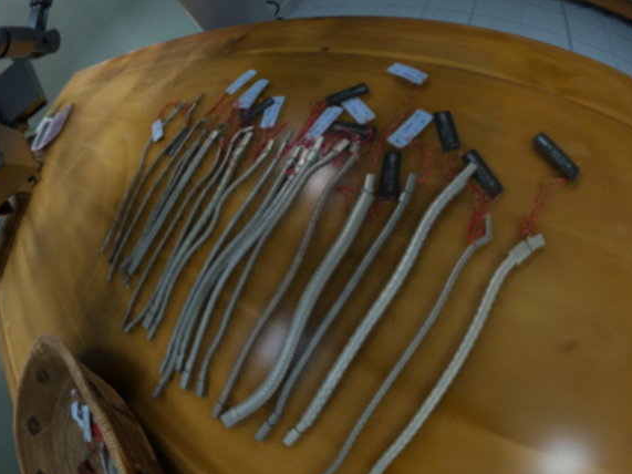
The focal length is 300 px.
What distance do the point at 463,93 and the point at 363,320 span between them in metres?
0.18

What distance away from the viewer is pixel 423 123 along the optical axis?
0.630 feet

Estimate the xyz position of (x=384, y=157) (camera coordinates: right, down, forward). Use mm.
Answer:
(47, -54, 198)

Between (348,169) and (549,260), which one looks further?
(348,169)

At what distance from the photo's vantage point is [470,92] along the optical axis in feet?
0.63

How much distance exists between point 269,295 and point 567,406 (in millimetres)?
198

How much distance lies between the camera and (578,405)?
10.4 centimetres

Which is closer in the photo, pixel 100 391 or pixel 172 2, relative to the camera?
pixel 100 391

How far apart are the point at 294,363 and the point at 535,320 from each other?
142mm

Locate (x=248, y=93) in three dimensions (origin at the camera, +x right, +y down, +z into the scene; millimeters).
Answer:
(-66, -141, 269)

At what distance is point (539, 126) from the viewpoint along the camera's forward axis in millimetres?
165

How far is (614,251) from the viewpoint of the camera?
0.400ft

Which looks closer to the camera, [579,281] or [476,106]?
[579,281]

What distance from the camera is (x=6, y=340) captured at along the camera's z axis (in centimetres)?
34.5

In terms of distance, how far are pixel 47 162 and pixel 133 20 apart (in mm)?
952

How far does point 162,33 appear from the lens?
1115 millimetres

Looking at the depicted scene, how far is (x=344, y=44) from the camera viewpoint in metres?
0.26
